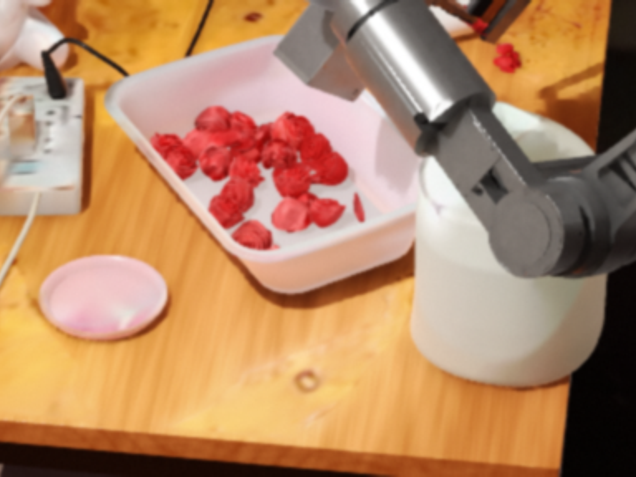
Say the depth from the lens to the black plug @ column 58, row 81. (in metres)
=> 2.58
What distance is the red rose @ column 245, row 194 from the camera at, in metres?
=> 2.49
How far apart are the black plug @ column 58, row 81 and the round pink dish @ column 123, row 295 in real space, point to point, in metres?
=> 0.26
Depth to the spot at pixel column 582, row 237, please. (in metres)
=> 2.05
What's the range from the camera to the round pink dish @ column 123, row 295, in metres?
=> 2.41
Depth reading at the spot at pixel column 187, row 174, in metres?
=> 2.53
